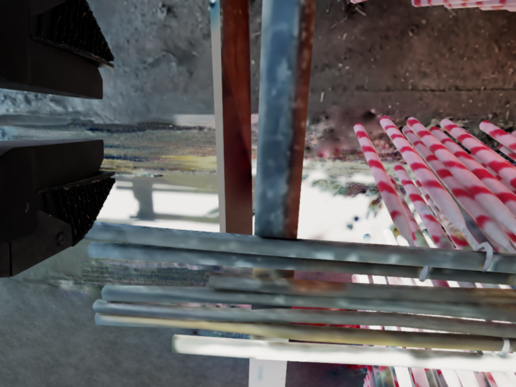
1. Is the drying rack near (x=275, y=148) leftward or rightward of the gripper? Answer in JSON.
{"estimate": "right"}
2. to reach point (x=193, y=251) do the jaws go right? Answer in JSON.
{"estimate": true}
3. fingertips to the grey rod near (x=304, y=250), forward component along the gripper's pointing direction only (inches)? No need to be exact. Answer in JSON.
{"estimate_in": 2}
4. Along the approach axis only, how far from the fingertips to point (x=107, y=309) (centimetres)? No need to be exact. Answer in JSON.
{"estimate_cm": 6}
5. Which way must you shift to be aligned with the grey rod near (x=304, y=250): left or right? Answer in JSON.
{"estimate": "right"}
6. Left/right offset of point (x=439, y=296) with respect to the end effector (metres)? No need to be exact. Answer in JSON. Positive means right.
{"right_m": 0.18}
